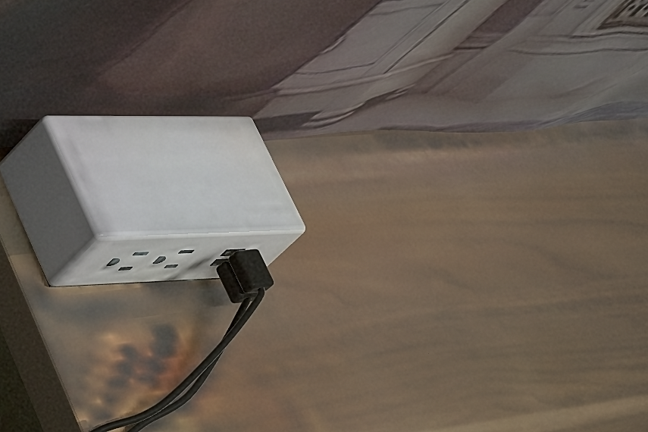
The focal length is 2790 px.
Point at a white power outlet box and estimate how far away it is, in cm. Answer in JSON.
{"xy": [69, 195], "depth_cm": 130.2}
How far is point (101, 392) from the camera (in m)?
1.30
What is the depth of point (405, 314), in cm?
147.7
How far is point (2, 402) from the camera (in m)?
2.50
